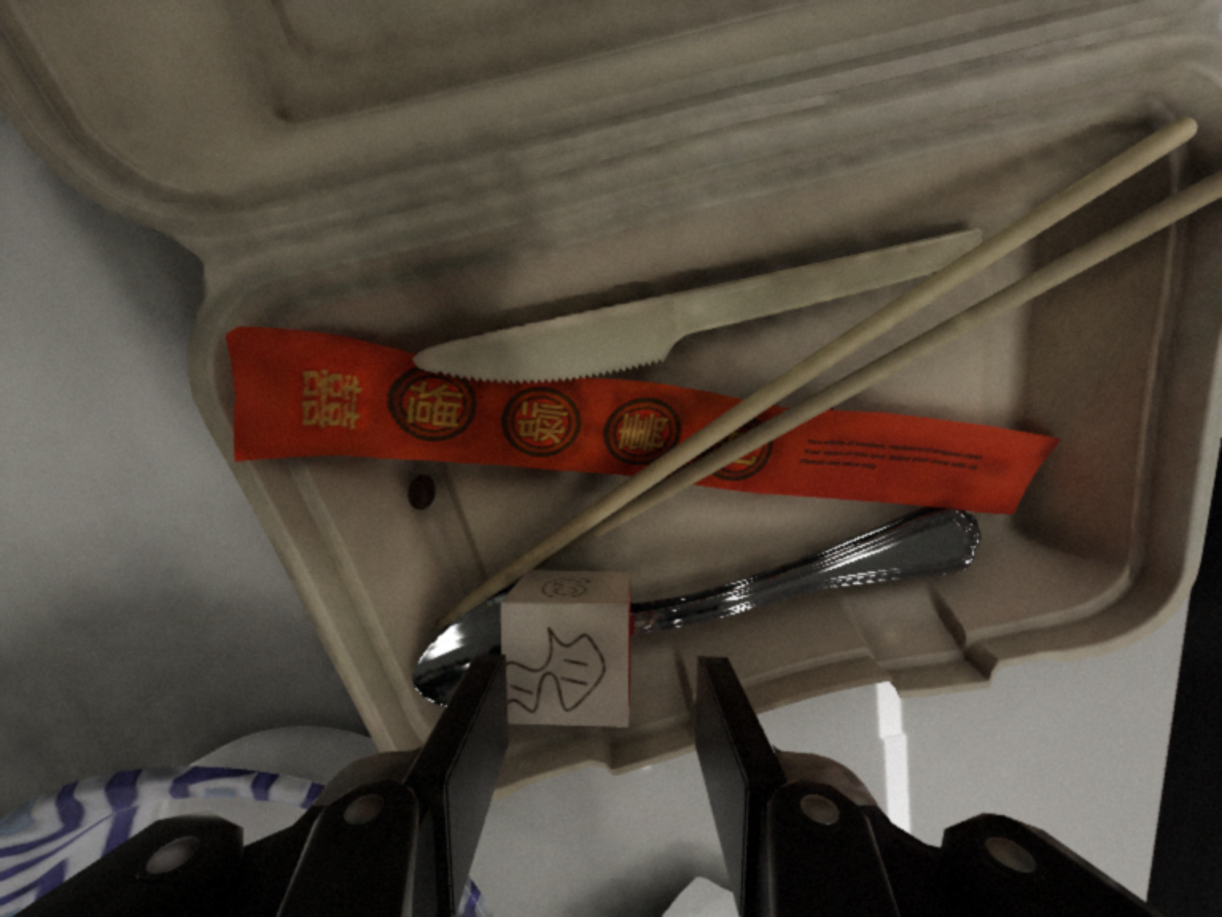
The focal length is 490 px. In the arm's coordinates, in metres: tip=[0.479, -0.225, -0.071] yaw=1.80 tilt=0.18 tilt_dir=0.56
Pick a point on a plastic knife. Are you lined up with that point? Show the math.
Plastic knife: at (568, 347)
Spot straight below the gripper: (599, 672)
Error right in the image ≈ -0.006 m
Error up in the image ≈ 0.073 m
Image right, in the arm's axes = (cos(yaw), sin(yaw)) = (cos(1.80), sin(1.80)) = (-0.227, 0.974)
Image up, in the arm's axes = (-sin(yaw), cos(yaw)) = (-0.974, -0.227)
Move = error right × image right + error up × image up = -0.006 × (-0.227, 0.974) + 0.073 × (-0.974, -0.227) = (-0.070, -0.022) m
Target = tip + move = (0.479, -0.225) + (-0.070, -0.022) = (0.409, -0.247) m
Length of the move = √((-0.070)² + (-0.022)²) = 0.073 m
Lined up (within 0.02 m)? 0.073 ≥ 0.02, so no
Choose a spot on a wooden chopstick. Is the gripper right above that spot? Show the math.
Wooden chopstick: at (635, 507)
Spot straight below the gripper: (599, 672)
Error right in the image ≈ 0.011 m
Error up in the image ≈ 0.030 m
Image right, in the arm's axes = (cos(yaw), sin(yaw)) = (cos(1.80), sin(1.80)) = (-0.227, 0.974)
Image up, in the arm's axes = (-sin(yaw), cos(yaw)) = (-0.974, -0.227)
Move = error right × image right + error up × image up = 0.011 × (-0.227, 0.974) + 0.030 × (-0.974, -0.227) = (-0.032, 0.004) m
Target = tip + move = (0.479, -0.225) + (-0.032, 0.004) = (0.447, -0.221) m
Length of the move = √((-0.032)² + 0.004²) = 0.032 m
Lined up (within 0.02 m)? 0.032 ≥ 0.02, so no
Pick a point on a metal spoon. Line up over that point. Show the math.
Metal spoon: at (904, 545)
Spot straight below the gripper: (599, 672)
Error right in the image ≈ 0.094 m
Error up in the image ≈ 0.014 m
Image right, in the arm's axes = (cos(yaw), sin(yaw)) = (cos(1.80), sin(1.80)) = (-0.227, 0.974)
Image up, in the arm's axes = (-sin(yaw), cos(yaw)) = (-0.974, -0.227)
Move = error right × image right + error up × image up = 0.094 × (-0.227, 0.974) + 0.014 × (-0.974, -0.227) = (-0.035, 0.088) m
Target = tip + move = (0.479, -0.225) + (-0.035, 0.088) = (0.444, -0.137) m
Length of the move = √((-0.035)² + 0.088²) = 0.095 m
Lined up already (within 0.02 m)? 0.095 ≥ 0.02, so no
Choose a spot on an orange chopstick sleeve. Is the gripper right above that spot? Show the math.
Orange chopstick sleeve: at (295, 405)
Spot straight below the gripper: (599, 672)
Error right in the image ≈ -0.068 m
Error up in the image ≈ 0.061 m
Image right, in the arm's axes = (cos(yaw), sin(yaw)) = (cos(1.80), sin(1.80)) = (-0.227, 0.974)
Image up, in the arm's axes = (-sin(yaw), cos(yaw)) = (-0.974, -0.227)
Move = error right × image right + error up × image up = -0.068 × (-0.227, 0.974) + 0.061 × (-0.974, -0.227) = (-0.044, -0.080) m
Target = tip + move = (0.479, -0.225) + (-0.044, -0.080) = (0.435, -0.305) m
Length of the move = √((-0.044)² + (-0.080)²) = 0.091 m
Lined up (within 0.02 m)? 0.091 ≥ 0.02, so no
